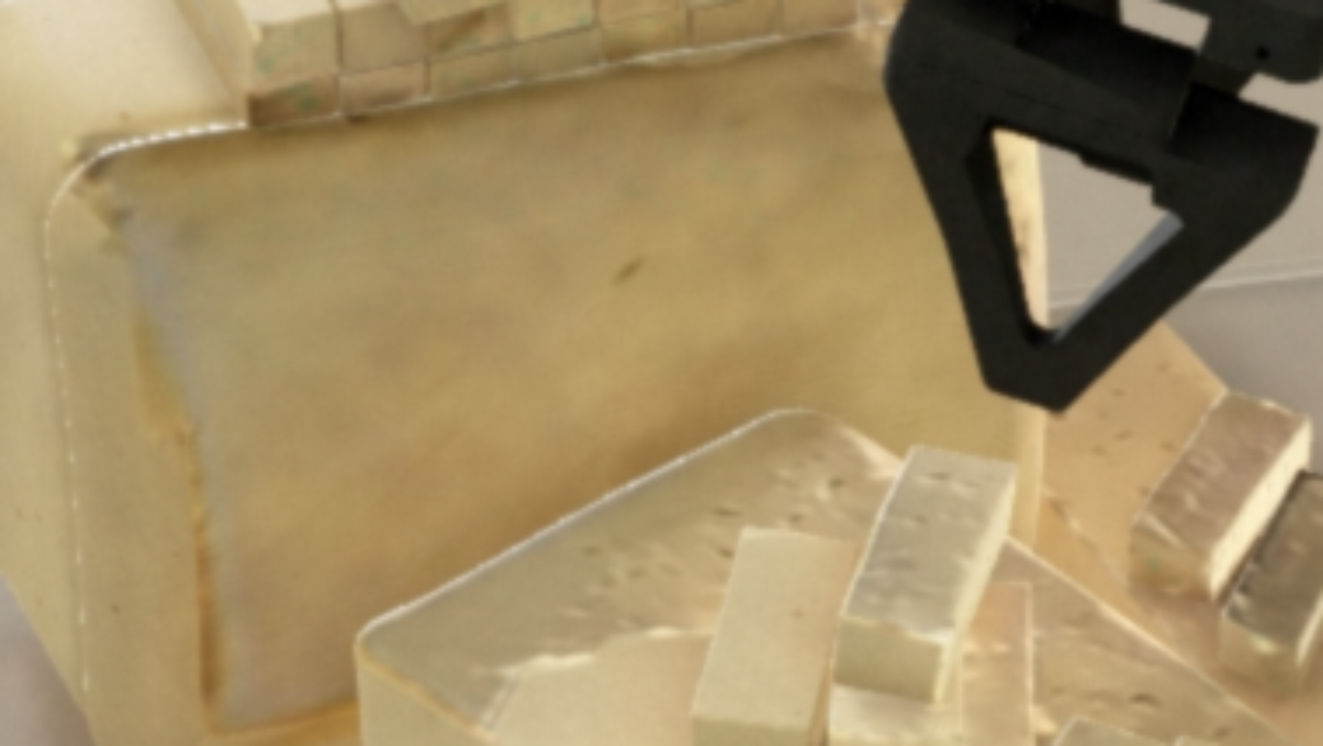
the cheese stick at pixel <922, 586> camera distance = 93.9 cm
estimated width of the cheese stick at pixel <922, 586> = 2.1 cm
